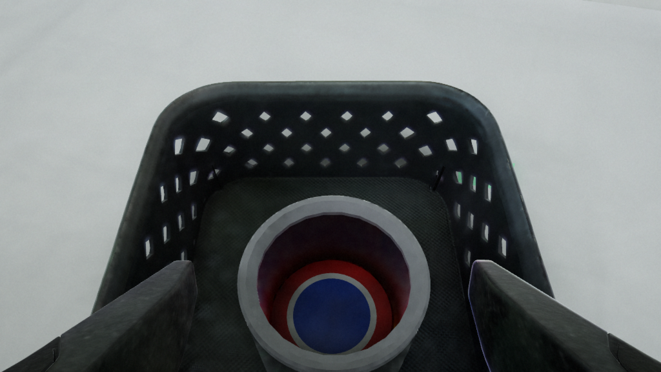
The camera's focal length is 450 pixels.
From the lens, the surface at (x=37, y=67) is about 29.1 cm away.
The real-world distance between the surface at (x=599, y=280) and the surface at (x=6, y=5) is approximately 42.6 cm.
The surface at (x=490, y=152) and the surface at (x=409, y=213) differ in depth, and the closer of them is the surface at (x=490, y=152).
